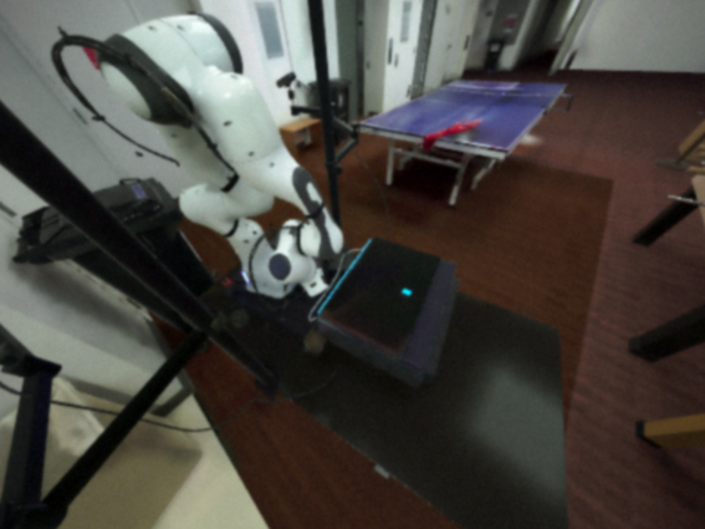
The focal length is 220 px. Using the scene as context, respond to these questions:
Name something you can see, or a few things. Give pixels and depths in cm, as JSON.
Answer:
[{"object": "dark flat box", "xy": [377, 360], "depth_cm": 56.7}, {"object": "black flat rectangular box", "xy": [399, 288], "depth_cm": 65.9}, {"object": "red cloth", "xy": [427, 142], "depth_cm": 212.0}]

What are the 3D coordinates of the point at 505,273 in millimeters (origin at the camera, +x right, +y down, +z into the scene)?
(1295, 75, 1954)

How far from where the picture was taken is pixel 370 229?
241.3 centimetres

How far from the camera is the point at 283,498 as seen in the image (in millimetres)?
1052

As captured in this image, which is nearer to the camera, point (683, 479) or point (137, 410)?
point (137, 410)

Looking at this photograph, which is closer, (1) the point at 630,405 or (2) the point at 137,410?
(2) the point at 137,410

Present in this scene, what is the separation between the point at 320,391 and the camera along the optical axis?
640 mm

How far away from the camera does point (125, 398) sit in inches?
41.31

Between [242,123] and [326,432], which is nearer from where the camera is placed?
[242,123]

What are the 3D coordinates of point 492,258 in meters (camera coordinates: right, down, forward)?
(1.258, -0.053, 2.073)

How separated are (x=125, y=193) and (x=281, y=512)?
1652mm

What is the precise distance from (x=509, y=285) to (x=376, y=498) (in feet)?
5.585

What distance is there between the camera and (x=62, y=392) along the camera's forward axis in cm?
76.4

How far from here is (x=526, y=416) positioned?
59.8cm

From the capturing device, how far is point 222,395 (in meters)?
1.348

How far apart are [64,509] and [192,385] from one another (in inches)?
56.30

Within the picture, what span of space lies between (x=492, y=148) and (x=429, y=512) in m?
2.351

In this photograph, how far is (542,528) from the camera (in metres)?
0.471
